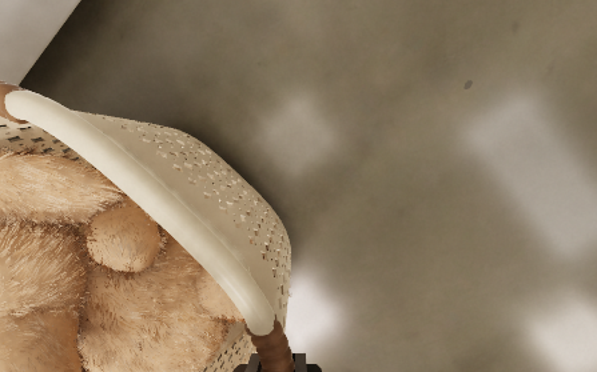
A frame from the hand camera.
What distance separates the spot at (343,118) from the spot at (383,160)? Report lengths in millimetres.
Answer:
44 mm.
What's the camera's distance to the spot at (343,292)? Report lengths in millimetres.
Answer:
302 mm.
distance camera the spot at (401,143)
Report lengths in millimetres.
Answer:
264 mm.
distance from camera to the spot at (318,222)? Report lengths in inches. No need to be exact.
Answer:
11 in.
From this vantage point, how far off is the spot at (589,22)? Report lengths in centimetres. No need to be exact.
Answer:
23 cm.
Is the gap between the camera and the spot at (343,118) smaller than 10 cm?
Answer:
No.
